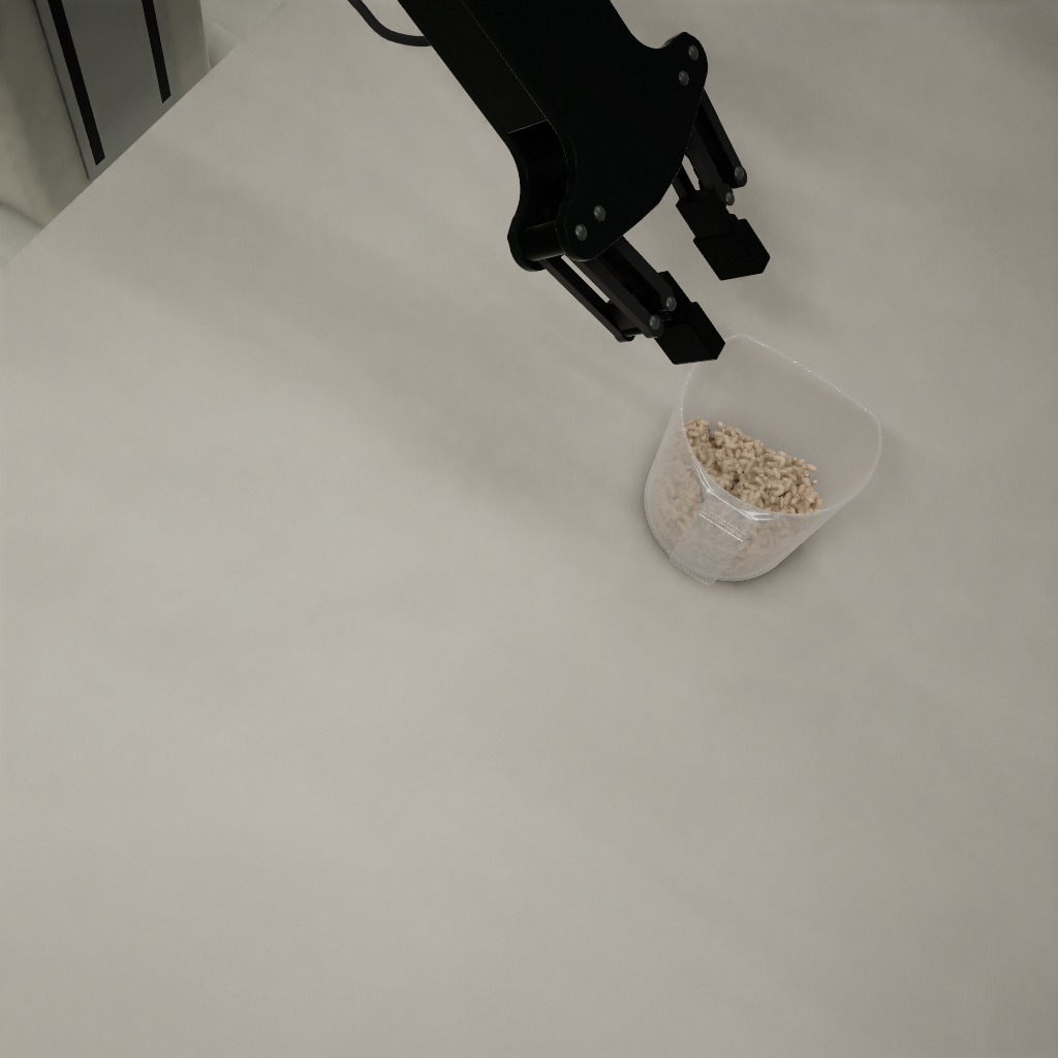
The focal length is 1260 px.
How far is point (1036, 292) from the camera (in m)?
0.55
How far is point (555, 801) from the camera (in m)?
0.44
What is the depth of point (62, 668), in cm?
43.9
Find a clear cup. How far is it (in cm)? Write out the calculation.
Pixel: (680, 510)
Edges: (685, 571), (814, 371)
Size in the image = √((814 − 685)² + (571 − 371)²) = 238 px
Actual size ≈ 8.3 cm
Distance from the camera = focal length × actual size ÷ size in the image = 1260 × 8.3 ÷ 238 = 43.9 cm
